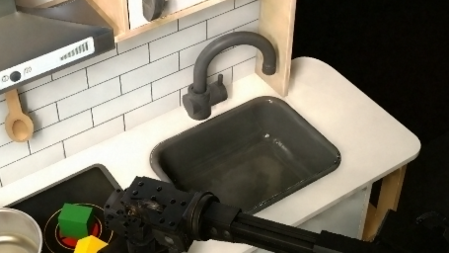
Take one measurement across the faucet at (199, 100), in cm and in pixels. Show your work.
Real size ≈ 6.2 cm
Opposite edges: (188, 115), (213, 83)
Size in pixels = √((213 − 188)² + (115 − 83)²) = 41 px
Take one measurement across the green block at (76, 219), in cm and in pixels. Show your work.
Real size ≈ 4.4 cm
Opposite edges: (73, 238), (79, 205)
Size in pixels = √((79 − 73)² + (238 − 205)²) = 34 px
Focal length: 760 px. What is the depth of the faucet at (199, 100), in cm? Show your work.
Depth = focal length × real size ÷ size in pixels = 760 × 6.2 ÷ 41 = 114.9 cm
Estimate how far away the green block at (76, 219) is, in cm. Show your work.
Depth = focal length × real size ÷ size in pixels = 760 × 4.4 ÷ 34 = 98.4 cm
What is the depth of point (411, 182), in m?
1.767
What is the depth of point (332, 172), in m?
1.067
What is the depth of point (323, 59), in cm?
211.0
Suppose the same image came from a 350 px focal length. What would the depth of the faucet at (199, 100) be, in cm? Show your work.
Depth = focal length × real size ÷ size in pixels = 350 × 6.2 ÷ 41 = 52.9 cm
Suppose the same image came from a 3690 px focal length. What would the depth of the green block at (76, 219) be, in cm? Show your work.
Depth = focal length × real size ÷ size in pixels = 3690 × 4.4 ÷ 34 = 477.5 cm
